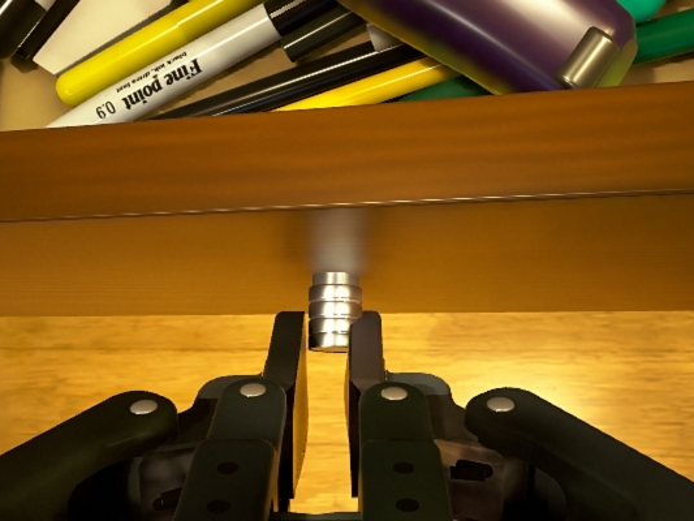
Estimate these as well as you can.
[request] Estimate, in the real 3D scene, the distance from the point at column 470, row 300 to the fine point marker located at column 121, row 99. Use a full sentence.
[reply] The distance separating the point at column 470, row 300 and the fine point marker located at column 121, row 99 is roughly 12.5 cm.
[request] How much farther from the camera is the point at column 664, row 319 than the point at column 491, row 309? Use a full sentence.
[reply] Along the viewing axis, the point at column 664, row 319 lies beyond the point at column 491, row 309 by 89.9 cm.
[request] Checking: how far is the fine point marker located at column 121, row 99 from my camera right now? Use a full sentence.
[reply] The fine point marker located at column 121, row 99 lies at roughly 26.2 cm from the camera.
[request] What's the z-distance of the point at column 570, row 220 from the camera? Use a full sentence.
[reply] The depth of the point at column 570, row 220 is 13.5 cm.
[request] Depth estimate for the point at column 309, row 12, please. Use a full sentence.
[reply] From the viewpoint of this photo, the point at column 309, row 12 is 25.3 cm away.
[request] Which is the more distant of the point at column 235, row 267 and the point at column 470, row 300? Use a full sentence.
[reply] Of the point at column 235, row 267 and the point at column 470, row 300, the more distant from the viewpoint is the point at column 470, row 300.
